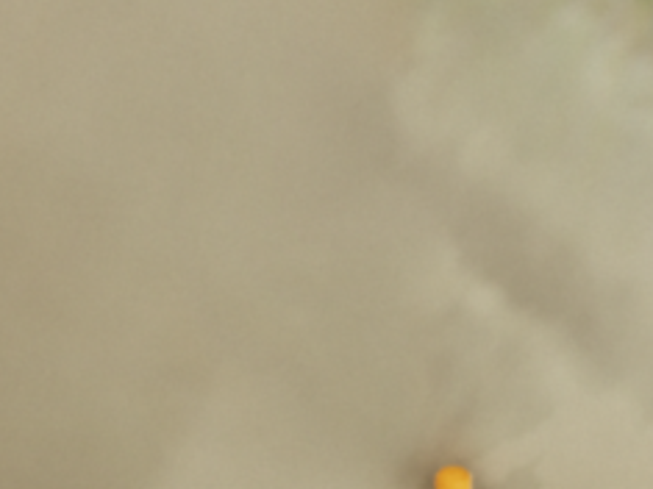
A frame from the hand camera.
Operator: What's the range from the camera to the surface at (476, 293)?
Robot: Depth: 17.0 cm.
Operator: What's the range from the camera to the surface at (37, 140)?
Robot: Depth: 20.3 cm.
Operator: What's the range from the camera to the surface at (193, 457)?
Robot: Depth: 20.0 cm.
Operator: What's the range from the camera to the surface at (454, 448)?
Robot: Depth: 17.6 cm.
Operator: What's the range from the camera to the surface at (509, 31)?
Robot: Depth: 16.0 cm.
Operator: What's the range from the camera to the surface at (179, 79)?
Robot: Depth: 18.9 cm.
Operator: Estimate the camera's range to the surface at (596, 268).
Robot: Depth: 15.8 cm.
